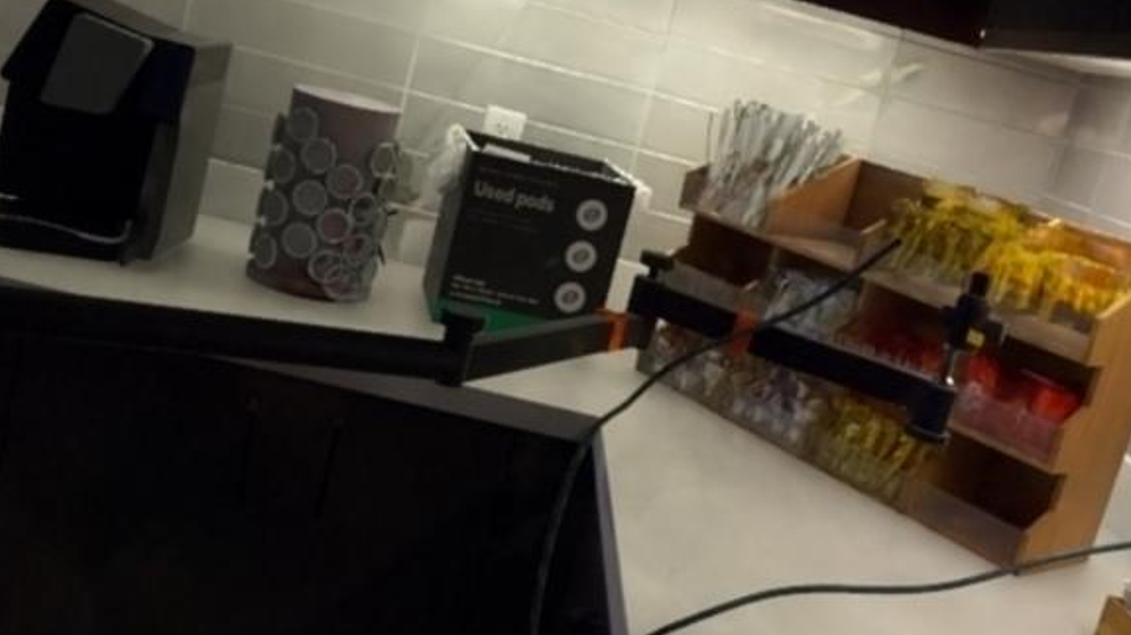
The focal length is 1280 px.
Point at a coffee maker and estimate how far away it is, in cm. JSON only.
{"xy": [99, 71], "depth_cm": 172.8}
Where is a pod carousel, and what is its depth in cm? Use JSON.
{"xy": [339, 132], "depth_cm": 184.2}
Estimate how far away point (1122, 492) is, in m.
1.778
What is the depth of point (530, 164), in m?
1.900
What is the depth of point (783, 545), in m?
1.399
